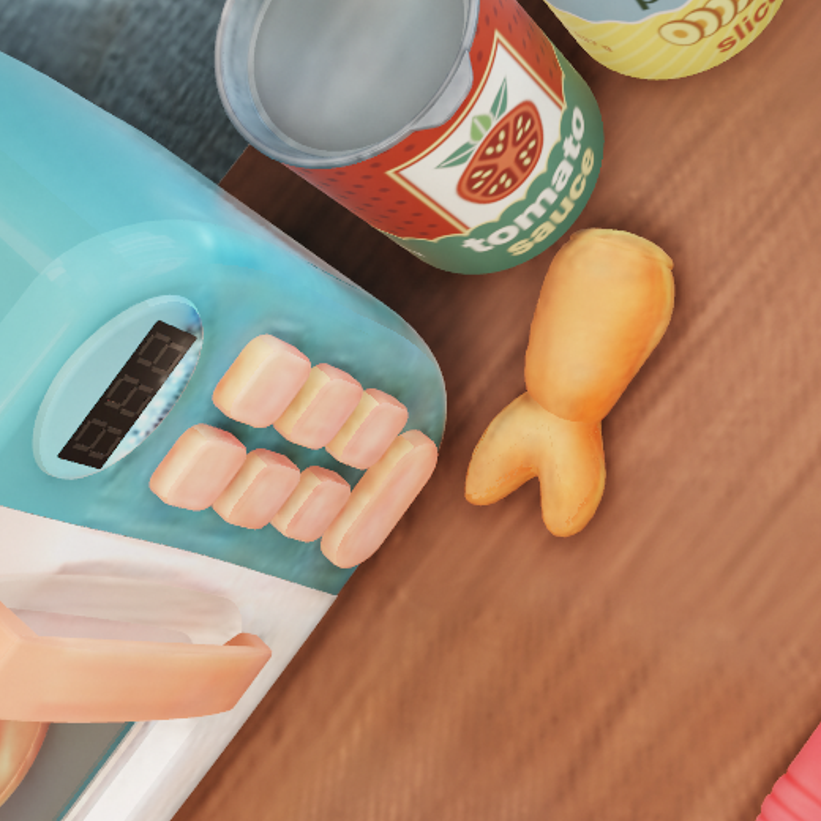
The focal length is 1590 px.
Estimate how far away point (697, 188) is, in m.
0.404
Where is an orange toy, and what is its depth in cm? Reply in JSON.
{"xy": [597, 311], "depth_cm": 38.0}
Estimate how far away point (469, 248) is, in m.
0.400
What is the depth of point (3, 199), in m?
0.285
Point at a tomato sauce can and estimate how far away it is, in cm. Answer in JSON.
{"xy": [344, 35], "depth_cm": 36.3}
